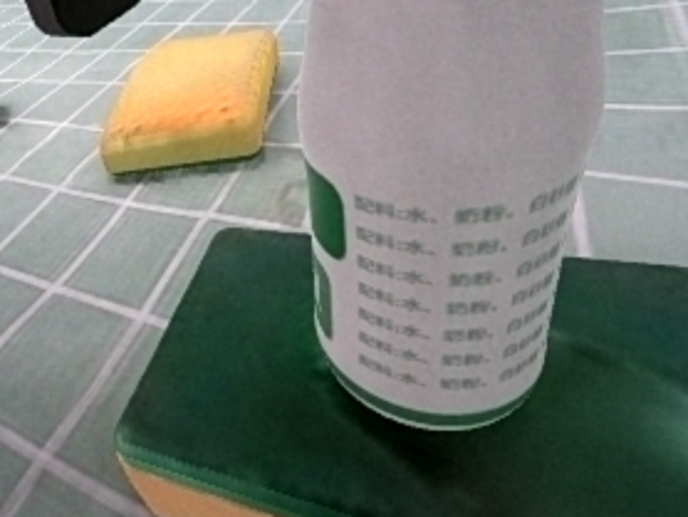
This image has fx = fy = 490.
Of the surface at 60,491 and the yellow sponge @ 154,124, the more distant from the viewpoint is the yellow sponge @ 154,124.
Of the surface at 167,295 and the surface at 553,357, the more distant from the viewpoint is the surface at 167,295.
Of the surface at 189,481 and the surface at 11,369, the more distant from the viewpoint is the surface at 11,369.
Of the surface at 58,364 and the surface at 456,265, the more distant from the viewpoint is the surface at 58,364.
The estimated distance from the surface at 11,369 to the yellow sponge @ 154,124 is 10.6 cm.
In the real scene, the surface at 167,295 and the surface at 60,491 are separated by 6.0 cm, point to point.
As the crow flies, the surface at 189,481 to the surface at 553,357 is 6.7 cm.
